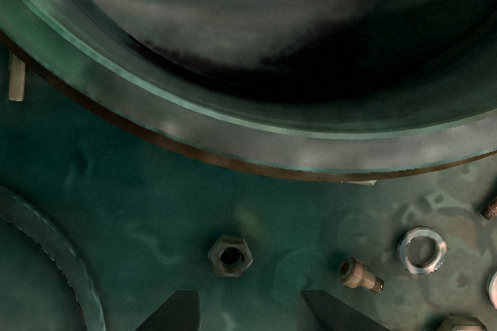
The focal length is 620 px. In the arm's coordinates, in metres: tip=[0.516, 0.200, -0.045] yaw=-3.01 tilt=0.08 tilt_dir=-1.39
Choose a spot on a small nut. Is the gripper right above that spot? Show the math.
Small nut: at (221, 242)
Spot straight below the gripper: (234, 250)
Gap right in the picture: about -0.004 m
Gap up in the picture: about 0.003 m
Picture right, in the arm's axes = (cos(yaw), sin(yaw)) = (cos(-3.01), sin(-3.01)) = (-0.991, -0.131)
Picture up, in the arm's axes = (-sin(yaw), cos(yaw)) = (0.131, -0.991)
Move = gap right * picture right + gap up * picture up = -0.004 * (-0.991, -0.131) + 0.003 * (0.131, -0.991) = (0.004, -0.002) m
Goal = tip + move = (0.516, 0.200) + (0.004, -0.002) = (0.520, 0.198) m
Length of the move = sqrt(0.004^2 + (-0.002)^2) = 0.004 m
Lined up (within 0.02 m)? 0.004 < 0.02, so yes
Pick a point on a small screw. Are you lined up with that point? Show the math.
Small screw: at (355, 267)
Spot straight below the gripper: (234, 250)
Gap right in the picture: about 0.026 m
Gap up in the picture: about -0.001 m
Picture right, in the arm's axes = (cos(yaw), sin(yaw)) = (cos(-3.01), sin(-3.01)) = (-0.991, -0.131)
Picture up, in the arm's axes = (-sin(yaw), cos(yaw)) = (0.131, -0.991)
Move = gap right * picture right + gap up * picture up = 0.026 * (-0.991, -0.131) + (-0.001) * (0.131, -0.991) = (-0.026, -0.002) m
Goal = tip + move = (0.516, 0.200) + (-0.026, -0.002) = (0.490, 0.198) m
Length of the move = sqrt((-0.026)^2 + (-0.002)^2) = 0.026 m
Lined up (within 0.02 m)? 0.026 >= 0.02, so no
